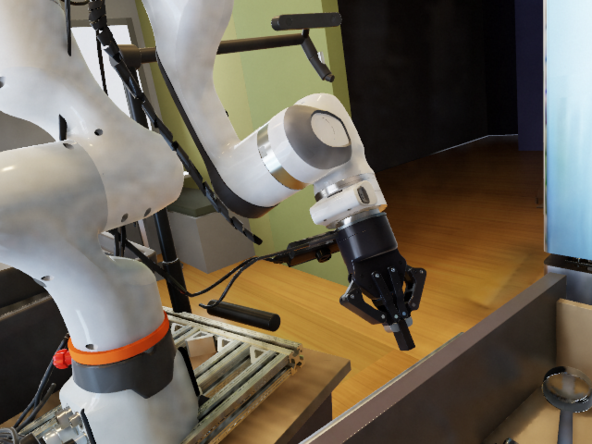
(1) From where the camera is, is the spot at column 203, row 425 the more distant one compared to the spot at column 42, row 257? Reply YES or NO.
Solution: YES.
(2) From where the camera is, is the spot at column 281, row 155 the more distant one compared to the pale blue panel seen at column 573, row 197? Reply YES or NO.
Solution: NO.
(3) what depth is the spot at column 149, row 296 at
Solution: 523 mm.
(4) How far does the camera sit from the spot at column 483, row 436?
Solution: 555 mm.
(5) Distance to the spot at column 575, row 126 exceeds distance to the spot at column 120, row 339 by how much?
Solution: 100 mm.
(6) Any idea how far the spot at column 120, row 339 is from the pale blue panel seen at column 573, row 197?
Solution: 615 mm.
